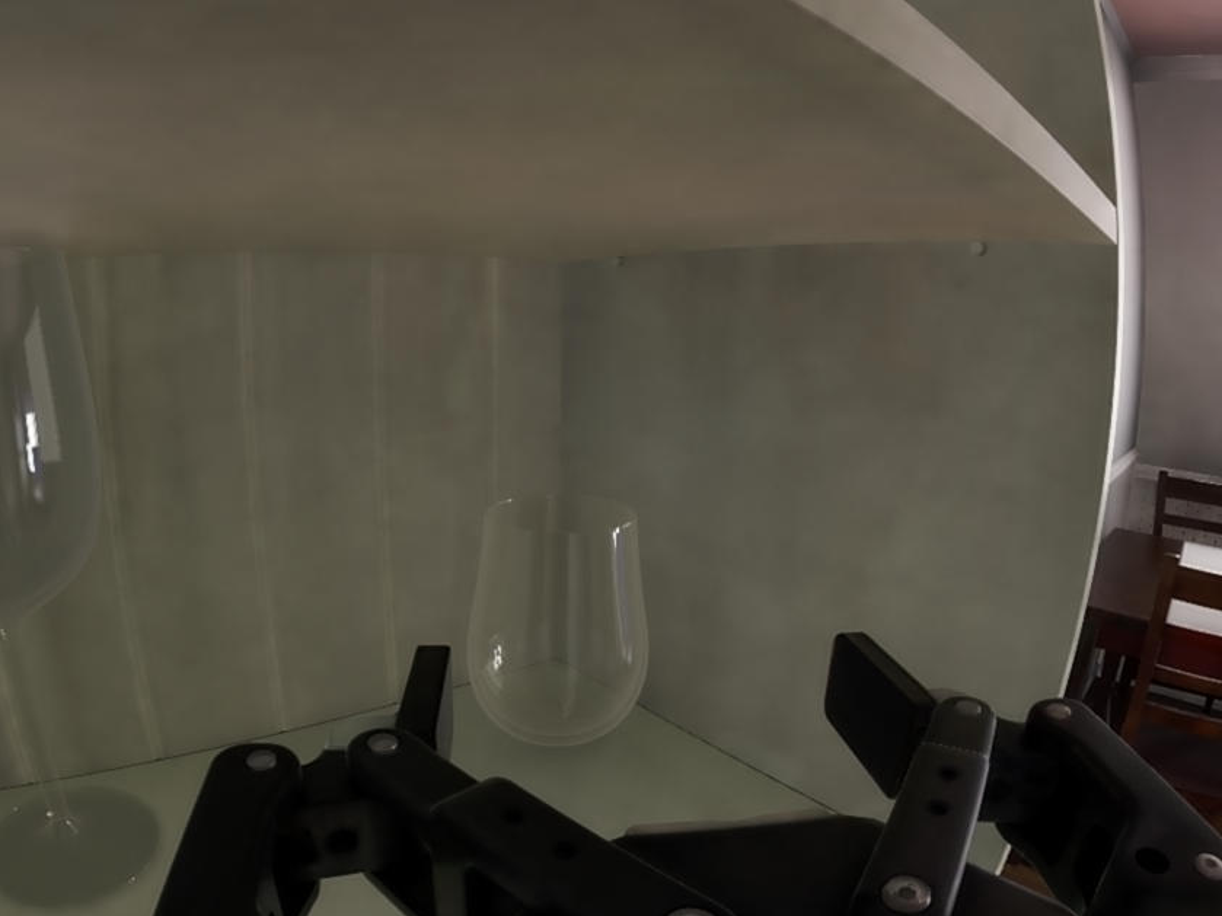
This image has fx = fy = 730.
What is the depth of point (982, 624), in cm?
21.8
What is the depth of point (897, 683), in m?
0.125
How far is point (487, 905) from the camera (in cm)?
8.7
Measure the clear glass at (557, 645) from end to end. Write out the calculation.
Actual size ~ 12.6 cm
Edges: (557, 494), (557, 745)
Size in the image = 745 - 494 = 251 px
